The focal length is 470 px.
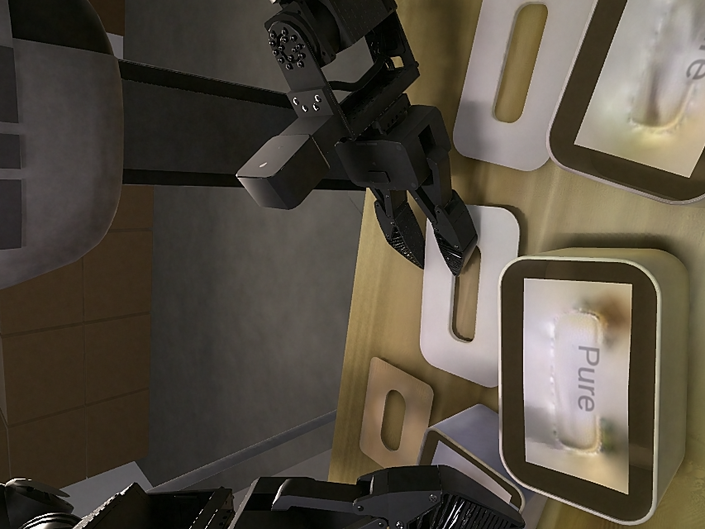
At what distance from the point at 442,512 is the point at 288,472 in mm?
648

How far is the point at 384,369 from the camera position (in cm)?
56.2

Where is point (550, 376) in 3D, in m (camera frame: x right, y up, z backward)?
(0.146, -0.082, -0.337)

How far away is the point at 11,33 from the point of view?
299mm

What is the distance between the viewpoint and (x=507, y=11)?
1.350ft

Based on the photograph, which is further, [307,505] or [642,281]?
[642,281]

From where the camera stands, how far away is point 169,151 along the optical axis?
2.025ft

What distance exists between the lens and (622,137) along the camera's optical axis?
0.956 feet

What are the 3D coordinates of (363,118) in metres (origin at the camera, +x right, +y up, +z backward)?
(0.008, 0.107, -0.345)

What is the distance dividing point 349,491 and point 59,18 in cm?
36.1

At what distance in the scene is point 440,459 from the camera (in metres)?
0.425

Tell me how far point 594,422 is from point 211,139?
565 millimetres

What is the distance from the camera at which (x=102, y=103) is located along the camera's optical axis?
348 millimetres

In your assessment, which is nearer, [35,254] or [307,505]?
[307,505]

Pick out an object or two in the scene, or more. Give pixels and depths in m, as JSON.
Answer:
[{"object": "cream tissue box", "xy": [575, 424], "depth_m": 0.330}]

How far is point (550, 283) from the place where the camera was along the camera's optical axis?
33.2cm

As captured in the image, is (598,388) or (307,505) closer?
(307,505)

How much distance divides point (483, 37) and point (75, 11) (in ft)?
1.083
